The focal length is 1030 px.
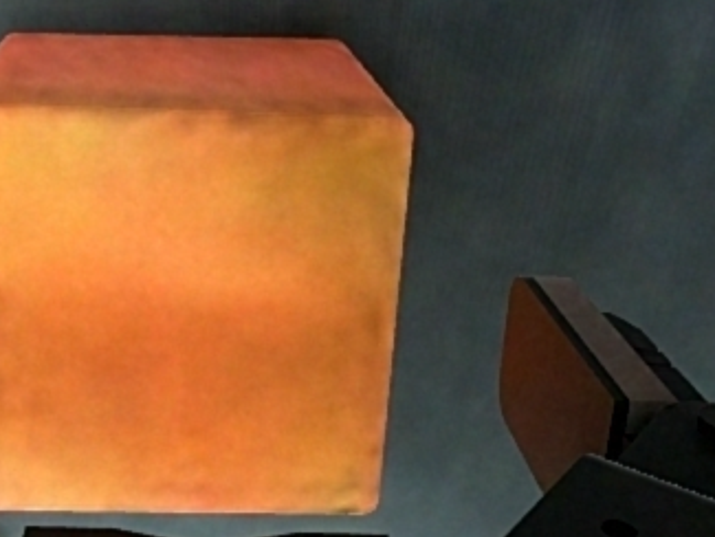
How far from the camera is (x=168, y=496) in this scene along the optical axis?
16.6 centimetres

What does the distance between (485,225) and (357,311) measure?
7.8 centimetres

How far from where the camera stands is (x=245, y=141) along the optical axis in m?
0.146

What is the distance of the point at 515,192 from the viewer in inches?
9.03

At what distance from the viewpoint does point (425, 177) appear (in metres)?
0.225

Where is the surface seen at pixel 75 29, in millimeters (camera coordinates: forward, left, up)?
(200, 57, 48)

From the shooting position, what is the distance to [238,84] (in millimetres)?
163

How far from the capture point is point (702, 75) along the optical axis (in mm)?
227

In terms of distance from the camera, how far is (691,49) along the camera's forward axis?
0.224 metres

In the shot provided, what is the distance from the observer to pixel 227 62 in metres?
0.178

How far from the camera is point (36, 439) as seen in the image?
15.9 centimetres

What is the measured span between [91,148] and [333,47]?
7.0cm

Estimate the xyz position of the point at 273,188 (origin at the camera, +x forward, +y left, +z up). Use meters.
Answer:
(0.150, 0.012, 0.012)

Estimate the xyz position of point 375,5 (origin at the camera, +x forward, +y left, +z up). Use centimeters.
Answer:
(20.9, -0.3, 5.3)
